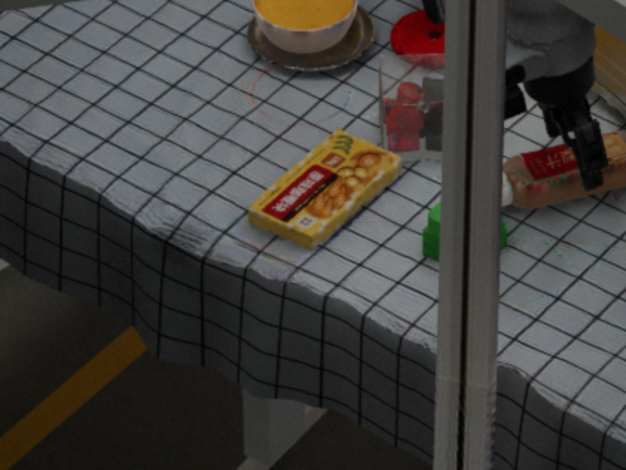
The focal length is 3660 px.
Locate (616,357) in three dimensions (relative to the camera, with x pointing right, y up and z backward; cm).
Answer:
(30.1, -12.2, -363.0)

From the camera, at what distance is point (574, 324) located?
3669 millimetres

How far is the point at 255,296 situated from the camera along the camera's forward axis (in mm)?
3752

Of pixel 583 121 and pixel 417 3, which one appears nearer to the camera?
pixel 583 121

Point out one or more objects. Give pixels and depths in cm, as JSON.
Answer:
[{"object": "bowl", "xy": [277, 34], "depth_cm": 395.2}]

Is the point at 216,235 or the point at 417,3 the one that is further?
the point at 417,3

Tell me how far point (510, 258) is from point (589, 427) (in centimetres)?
25.1

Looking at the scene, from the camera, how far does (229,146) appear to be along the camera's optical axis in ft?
12.723

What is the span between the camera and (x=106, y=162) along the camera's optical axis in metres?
3.860

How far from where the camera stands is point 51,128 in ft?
12.803

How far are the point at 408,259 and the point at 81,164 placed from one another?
37.4cm

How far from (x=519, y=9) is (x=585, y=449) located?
0.438 metres

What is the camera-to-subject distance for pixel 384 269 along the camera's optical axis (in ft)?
12.245

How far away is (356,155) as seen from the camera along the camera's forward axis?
12.578ft

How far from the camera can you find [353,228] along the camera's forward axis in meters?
3.782

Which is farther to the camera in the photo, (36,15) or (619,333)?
(36,15)

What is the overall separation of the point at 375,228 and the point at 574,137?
0.255 m

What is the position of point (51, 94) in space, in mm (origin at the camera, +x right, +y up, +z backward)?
(-282, 152, -3947)
